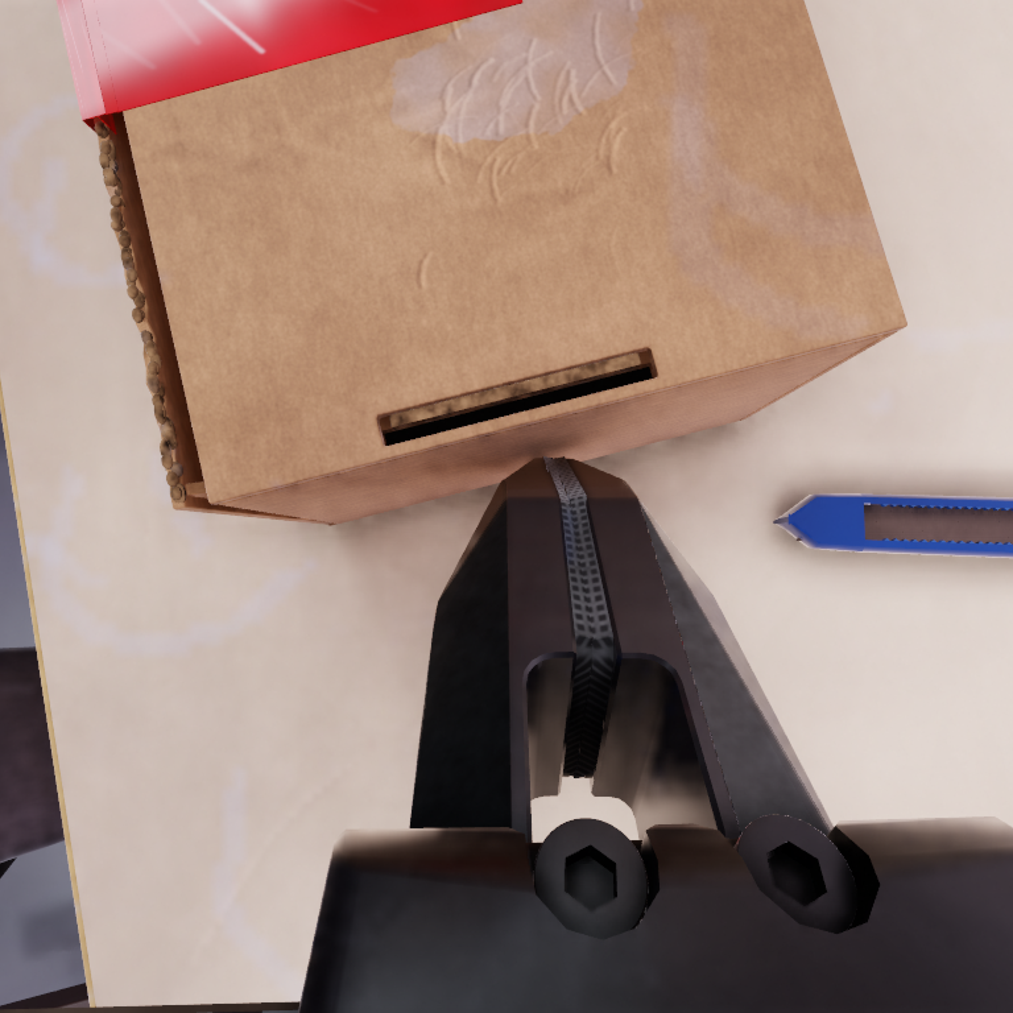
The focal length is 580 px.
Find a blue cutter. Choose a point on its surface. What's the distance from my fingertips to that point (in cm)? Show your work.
Where the fingertips would meet: at (552, 468), depth ≈ 10.6 cm
Blue cutter: at (1007, 530), depth ≈ 12.6 cm
Forward = object depth - fingertip depth = 12.6 - 10.6 = 2.0 cm
Right of the fingertips ≈ 10.0 cm
Down from the fingertips ≈ 1.2 cm
Total distance = sqrt(forward^2 + right^2 + down^2) = sqrt(2.0^2 + 10.0^2 + 1.2^2) = 10.3 cm
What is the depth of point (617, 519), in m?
0.072
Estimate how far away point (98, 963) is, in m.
0.122
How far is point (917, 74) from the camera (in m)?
0.142
